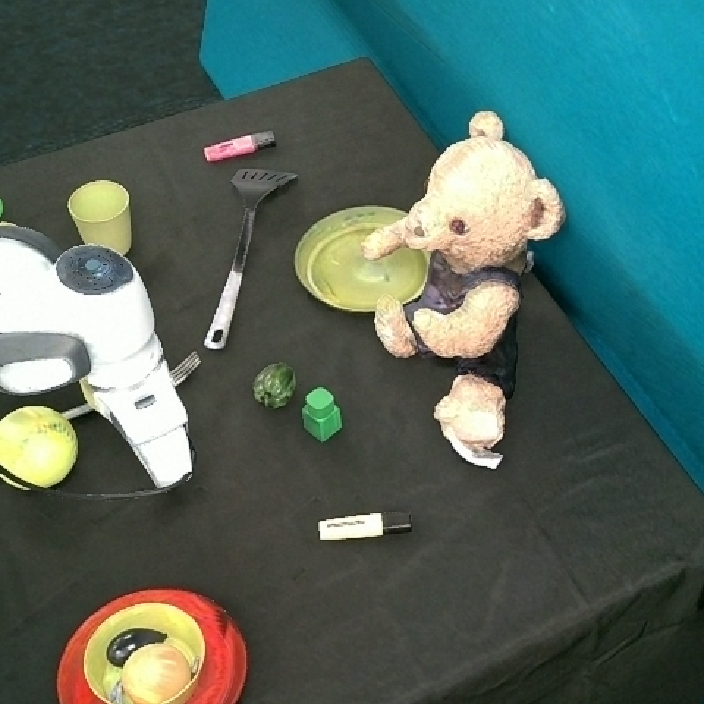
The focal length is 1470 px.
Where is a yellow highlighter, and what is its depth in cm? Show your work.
Pixel: (358, 522)
Edges: (319, 529), (384, 524)
Size in pixels = √((384 - 319)² + (529 - 524)²) = 65 px
True size ≈ 7.1 cm
Depth = focal length × true size / size in pixels = 1470 × 7.1 / 65 = 160.6 cm
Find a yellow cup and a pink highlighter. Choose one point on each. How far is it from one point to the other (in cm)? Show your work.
Yellow cup: at (101, 209), depth ≈ 189.8 cm
Pink highlighter: at (217, 153), depth ≈ 201.4 cm
Offset across the image ≈ 15.6 cm
Depth offset = 201.4 - 189.8 = 11.6 cm
Distance = √(offset across the image² + depth offset²) = √(15.6² + 11.6²) = 19.4 cm
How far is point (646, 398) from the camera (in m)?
1.800
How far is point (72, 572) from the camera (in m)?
1.588
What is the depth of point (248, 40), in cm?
267.2
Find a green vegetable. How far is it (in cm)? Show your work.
Pixel: (273, 382)
Edges: (264, 402), (287, 366)
Size in pixels = √((287 - 264)² + (402 - 366)²) = 43 px
True size ≈ 5.1 cm
Depth = focal length × true size / size in pixels = 1470 × 5.1 / 43 = 174.3 cm
